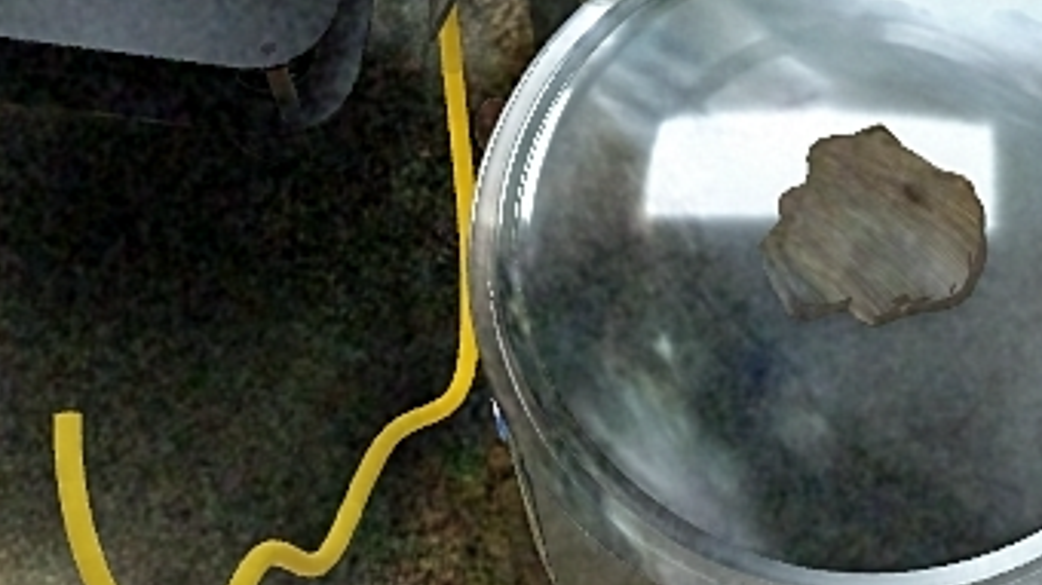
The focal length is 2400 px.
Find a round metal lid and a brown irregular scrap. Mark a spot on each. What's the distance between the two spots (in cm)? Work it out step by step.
Round metal lid: pixel (651, 169), depth ~ 173.2 cm
Brown irregular scrap: pixel (902, 246), depth ~ 169.0 cm
Gap in the image plane ~ 18.7 cm
Depth gap = 173.2 - 169.0 = 4.2 cm
Total distance = sqrt(gap in the image plane**2 + depth gap**2) = sqrt(18.7**2 + 4.2**2) = 19.2 cm
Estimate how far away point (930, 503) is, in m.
1.64
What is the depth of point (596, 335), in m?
1.68
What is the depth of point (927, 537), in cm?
162.8
